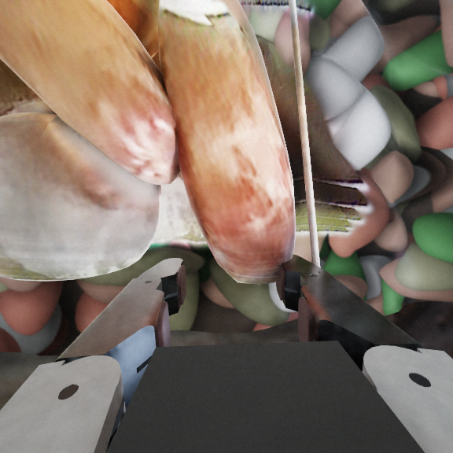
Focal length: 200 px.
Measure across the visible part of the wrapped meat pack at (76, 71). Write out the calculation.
Actual size ≈ 10.0 cm
Edges: (45, 103), (126, 22)
Size in the image = sqrt((126 - 45)^2 + (103 - 22)^2) = 115 px
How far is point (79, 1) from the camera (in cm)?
15.4
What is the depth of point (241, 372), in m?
0.036
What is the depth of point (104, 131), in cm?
15.7
